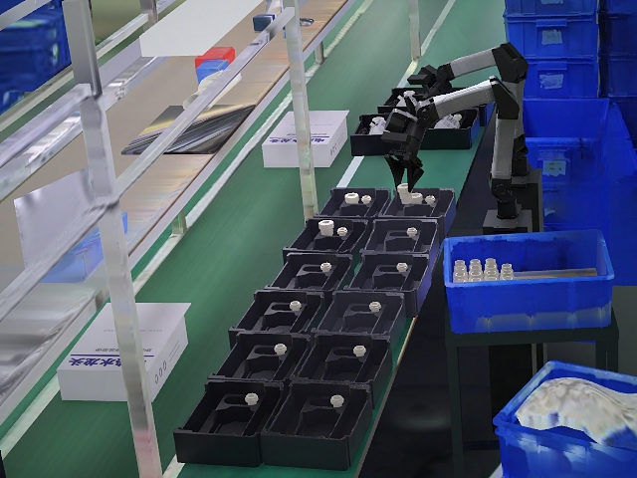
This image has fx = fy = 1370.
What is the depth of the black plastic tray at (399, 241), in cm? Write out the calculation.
Real size: about 21.4 cm
Edge pixels: (369, 238), (439, 245)
Size in pixels = sqrt((439 - 369)^2 + (245 - 238)^2) = 70 px
Depth = focal length * real size / size in pixels = 1370 * 21.4 / 70 = 418.8 cm
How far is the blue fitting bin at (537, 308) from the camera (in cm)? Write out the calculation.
Real size: about 47.1 cm
Edge pixels: (446, 286), (614, 277)
Size in pixels = sqrt((614 - 446)^2 + (286 - 277)^2) = 168 px
Depth = focal length * real size / size in pixels = 1370 * 47.1 / 168 = 384.1 cm
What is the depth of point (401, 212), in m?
4.45
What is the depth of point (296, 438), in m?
3.06
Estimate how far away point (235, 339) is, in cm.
359.5
